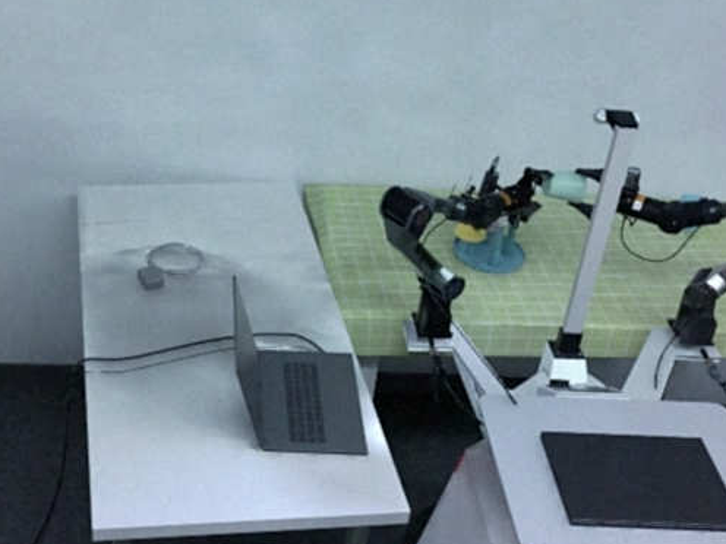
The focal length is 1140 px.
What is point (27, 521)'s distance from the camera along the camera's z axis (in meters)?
3.02

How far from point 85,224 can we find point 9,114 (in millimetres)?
386

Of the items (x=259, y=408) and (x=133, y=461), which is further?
(x=259, y=408)

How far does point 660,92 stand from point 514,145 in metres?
0.40

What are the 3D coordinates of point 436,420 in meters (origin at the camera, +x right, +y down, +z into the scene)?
(0.214, 0.448, 3.576)

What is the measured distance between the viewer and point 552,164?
3.23 meters

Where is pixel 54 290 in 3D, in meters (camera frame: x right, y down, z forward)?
(-0.909, 0.056, 3.298)

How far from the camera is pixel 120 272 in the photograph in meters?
2.72

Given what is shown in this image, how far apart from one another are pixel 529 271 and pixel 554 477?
31.10 inches

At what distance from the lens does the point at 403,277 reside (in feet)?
9.39

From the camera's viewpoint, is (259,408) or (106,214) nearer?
(259,408)

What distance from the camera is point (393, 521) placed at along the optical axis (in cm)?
224.2

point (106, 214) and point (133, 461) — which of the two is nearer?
point (133, 461)

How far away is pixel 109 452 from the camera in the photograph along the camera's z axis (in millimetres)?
2240

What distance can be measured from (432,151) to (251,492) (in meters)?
1.28

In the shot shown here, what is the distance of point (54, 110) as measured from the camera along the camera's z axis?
9.695 feet

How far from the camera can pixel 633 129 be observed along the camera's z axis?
2.37 meters

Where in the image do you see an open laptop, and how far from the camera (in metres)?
(289, 402), 2.416 metres
